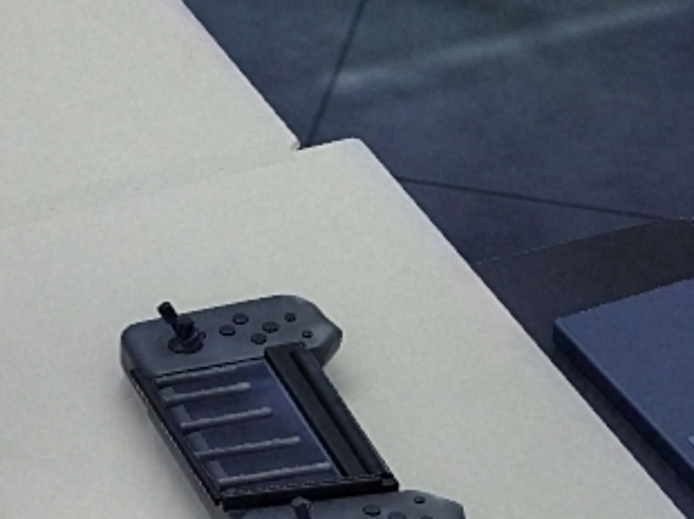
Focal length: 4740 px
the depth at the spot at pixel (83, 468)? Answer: 2.41 metres.
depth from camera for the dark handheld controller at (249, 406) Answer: 2.41 metres.
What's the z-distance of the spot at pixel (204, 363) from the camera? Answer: 2.44 metres.
